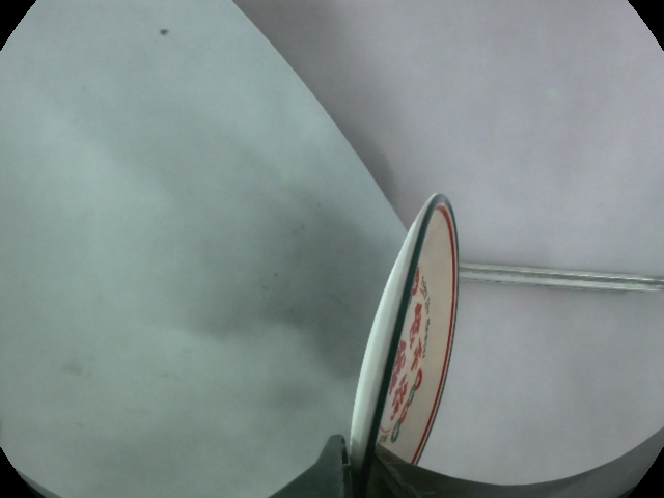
[request] Camera distance of the plate at (381, 403)?
[reply] 59 millimetres
[request] Determine whether the spot at pixel (449, 278) is located at a distance greater than 500 millimetres from the camera. Answer yes or no.
[reply] no
[request] Depth of the spot at pixel (576, 424) minus depth of the spot at pixel (86, 105)?
[reply] 187 millimetres
[request] What's the length of the vector from the plate at (381, 403) to the spot at pixel (576, 424)?
[reply] 506 millimetres
[request] Find the depth of the spot at pixel (540, 460).
[reply] 247 millimetres
[request] How much farther from the viewer is the spot at pixel (537, 248) than the spot at pixel (229, 200)?
[reply] 209 millimetres
[request] Give me the depth of the spot at pixel (134, 194).
[reply] 72 millimetres
